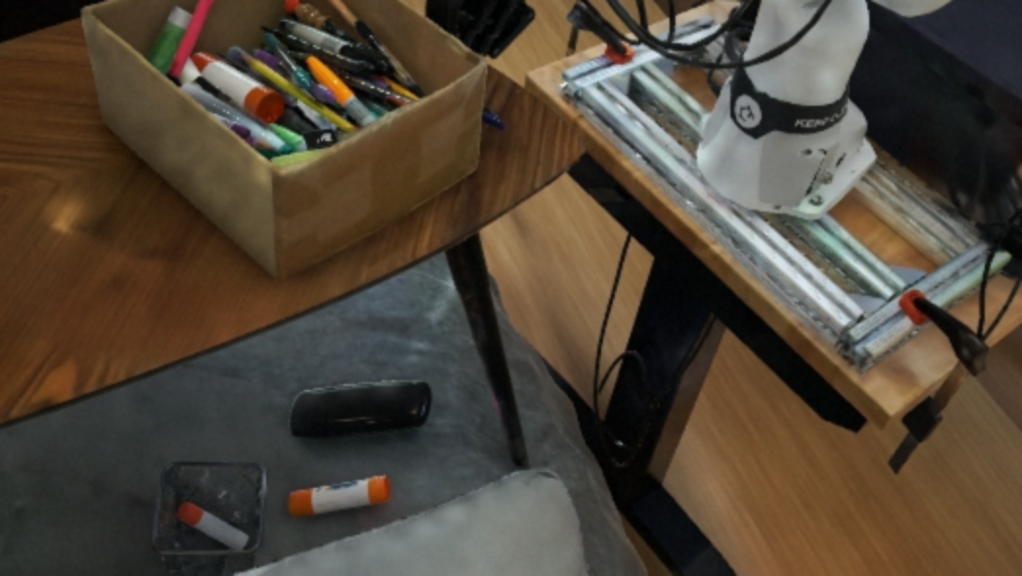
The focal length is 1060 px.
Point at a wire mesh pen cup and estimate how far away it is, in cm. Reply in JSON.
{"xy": [198, 545], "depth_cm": 108.6}
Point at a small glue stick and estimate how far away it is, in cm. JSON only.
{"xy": [220, 533], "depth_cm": 106.7}
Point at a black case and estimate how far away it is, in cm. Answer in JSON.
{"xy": [322, 406], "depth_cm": 120.5}
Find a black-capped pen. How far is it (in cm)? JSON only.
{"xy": [374, 46], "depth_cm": 86.7}
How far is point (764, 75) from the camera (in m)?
1.07
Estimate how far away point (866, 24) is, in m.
1.05
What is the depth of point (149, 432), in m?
1.18
